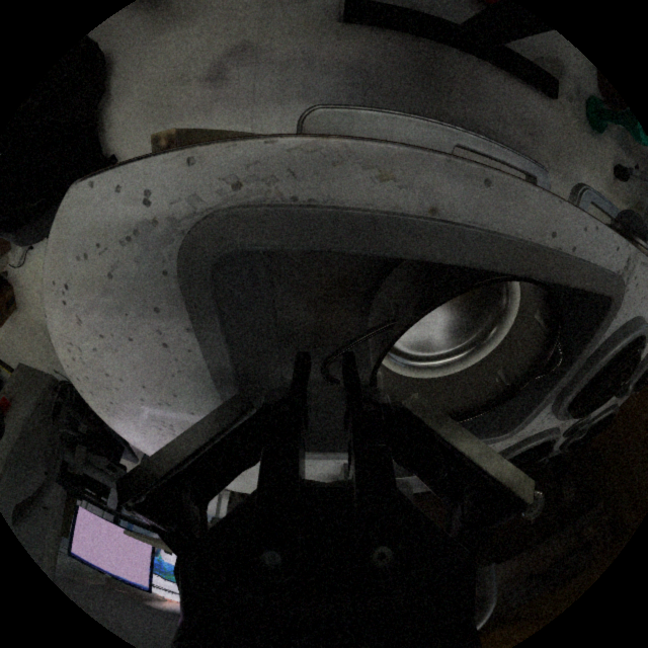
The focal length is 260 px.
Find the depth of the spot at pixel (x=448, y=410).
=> 17.7 cm.
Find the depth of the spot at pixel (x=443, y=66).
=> 33.7 cm.
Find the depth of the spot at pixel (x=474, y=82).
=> 35.0 cm.
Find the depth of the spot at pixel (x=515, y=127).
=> 40.3 cm.
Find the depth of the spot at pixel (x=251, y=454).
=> 9.1 cm.
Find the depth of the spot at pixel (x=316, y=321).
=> 18.5 cm.
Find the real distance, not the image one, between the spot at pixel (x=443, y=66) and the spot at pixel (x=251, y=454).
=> 76.5 cm.
